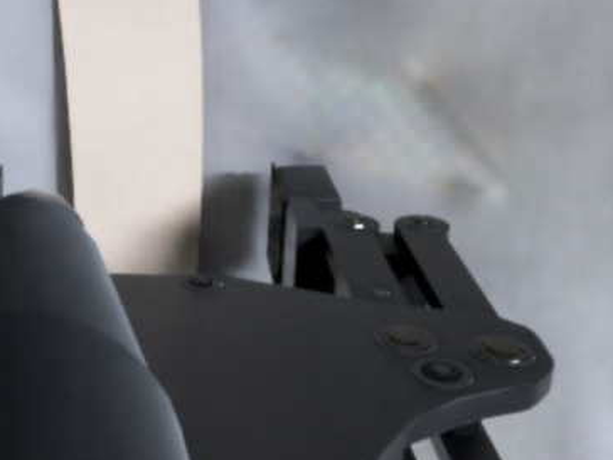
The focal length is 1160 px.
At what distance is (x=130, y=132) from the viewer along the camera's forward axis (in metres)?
0.193

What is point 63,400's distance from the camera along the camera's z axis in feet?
0.078

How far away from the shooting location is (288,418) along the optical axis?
0.111 m

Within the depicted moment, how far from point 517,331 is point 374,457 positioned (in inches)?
1.27

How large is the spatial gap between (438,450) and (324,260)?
33mm

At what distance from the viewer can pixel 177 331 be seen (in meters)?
0.126

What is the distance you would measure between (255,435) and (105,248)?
0.319 feet

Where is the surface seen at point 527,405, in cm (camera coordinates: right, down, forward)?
(2.2, 1.8, 12.2)

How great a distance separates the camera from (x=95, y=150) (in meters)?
0.193

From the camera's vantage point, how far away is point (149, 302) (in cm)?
13.2

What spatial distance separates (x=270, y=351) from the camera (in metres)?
0.123

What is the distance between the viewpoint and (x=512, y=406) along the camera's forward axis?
121 mm

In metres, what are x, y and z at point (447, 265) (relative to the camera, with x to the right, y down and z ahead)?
(0.018, 0.004, 0.155)

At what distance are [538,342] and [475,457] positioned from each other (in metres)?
0.019

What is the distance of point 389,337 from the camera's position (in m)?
0.128

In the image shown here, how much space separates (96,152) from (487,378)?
93mm

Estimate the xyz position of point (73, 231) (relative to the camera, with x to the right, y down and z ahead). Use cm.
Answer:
(-0.7, 0.0, 3.6)
